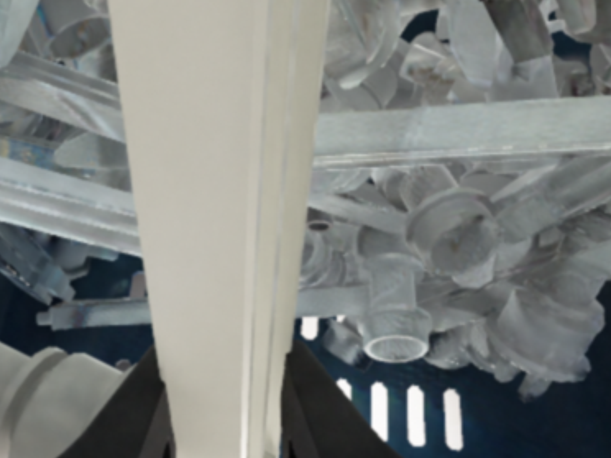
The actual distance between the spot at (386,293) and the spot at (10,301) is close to 20 cm.
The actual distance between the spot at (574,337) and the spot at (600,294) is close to 12 cm.
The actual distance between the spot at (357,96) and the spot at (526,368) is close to 12 cm.
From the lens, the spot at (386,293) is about 31 cm away.
